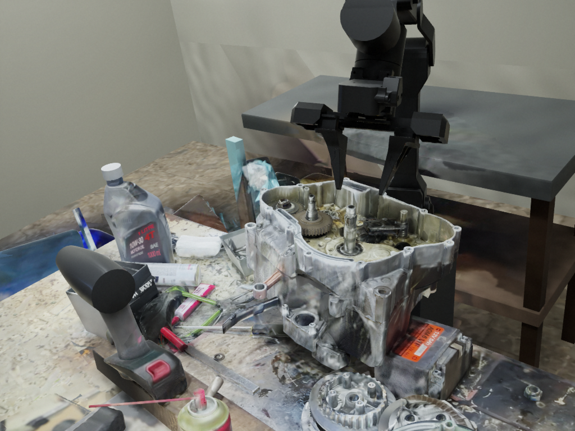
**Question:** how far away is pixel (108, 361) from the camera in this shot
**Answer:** Around 76.9 centimetres

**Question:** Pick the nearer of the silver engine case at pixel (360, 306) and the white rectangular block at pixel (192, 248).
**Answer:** The silver engine case

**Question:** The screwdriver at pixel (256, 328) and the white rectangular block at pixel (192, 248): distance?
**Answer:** Around 30.4 centimetres

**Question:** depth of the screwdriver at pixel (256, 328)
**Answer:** Around 93.9 centimetres

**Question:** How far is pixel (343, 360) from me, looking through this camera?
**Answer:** Around 79.6 centimetres

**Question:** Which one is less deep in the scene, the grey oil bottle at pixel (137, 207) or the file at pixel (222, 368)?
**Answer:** The file

